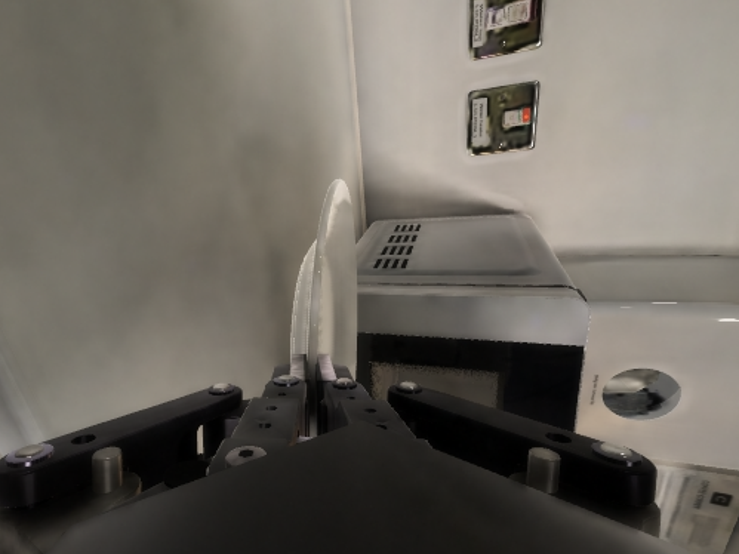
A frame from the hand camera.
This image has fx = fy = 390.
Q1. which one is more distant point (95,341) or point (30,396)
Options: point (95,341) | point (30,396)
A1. point (95,341)

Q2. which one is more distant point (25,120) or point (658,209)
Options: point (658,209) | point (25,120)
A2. point (658,209)

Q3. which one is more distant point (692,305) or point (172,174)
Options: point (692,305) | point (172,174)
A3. point (692,305)

